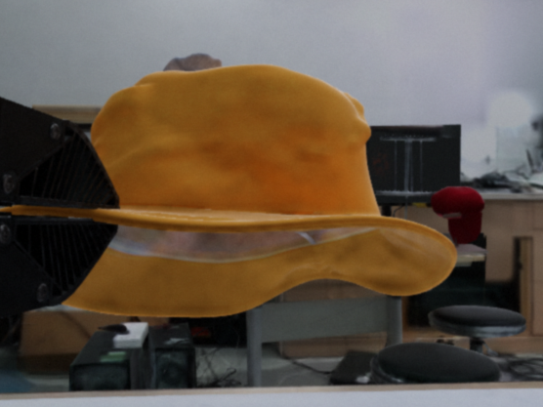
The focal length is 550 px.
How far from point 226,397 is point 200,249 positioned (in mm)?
316

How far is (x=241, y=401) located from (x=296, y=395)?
0.060 m

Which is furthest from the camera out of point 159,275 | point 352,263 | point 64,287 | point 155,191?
point 352,263

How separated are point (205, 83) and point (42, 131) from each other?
3.39 inches

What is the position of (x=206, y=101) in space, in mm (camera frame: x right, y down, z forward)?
(-25, -40, 216)

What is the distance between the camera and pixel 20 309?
141 mm

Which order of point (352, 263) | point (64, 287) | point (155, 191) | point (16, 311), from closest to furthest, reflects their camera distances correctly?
point (16, 311)
point (64, 287)
point (155, 191)
point (352, 263)

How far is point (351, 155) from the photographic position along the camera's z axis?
237mm

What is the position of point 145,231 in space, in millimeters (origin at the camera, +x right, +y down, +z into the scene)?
(-68, 15, 301)

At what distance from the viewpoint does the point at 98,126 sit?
232 millimetres

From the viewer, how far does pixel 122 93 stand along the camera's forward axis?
22.5 centimetres

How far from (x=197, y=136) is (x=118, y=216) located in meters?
0.053

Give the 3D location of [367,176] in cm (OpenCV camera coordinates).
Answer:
(4.7, -1.4, 27.0)

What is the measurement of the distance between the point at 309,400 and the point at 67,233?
47.8cm

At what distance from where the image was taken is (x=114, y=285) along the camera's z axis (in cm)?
30.1

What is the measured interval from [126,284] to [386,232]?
144mm

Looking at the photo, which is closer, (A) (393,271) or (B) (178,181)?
(B) (178,181)

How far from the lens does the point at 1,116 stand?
0.422 ft

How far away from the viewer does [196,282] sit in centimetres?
34.1

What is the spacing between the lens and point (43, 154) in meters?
0.147

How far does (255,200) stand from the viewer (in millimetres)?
218
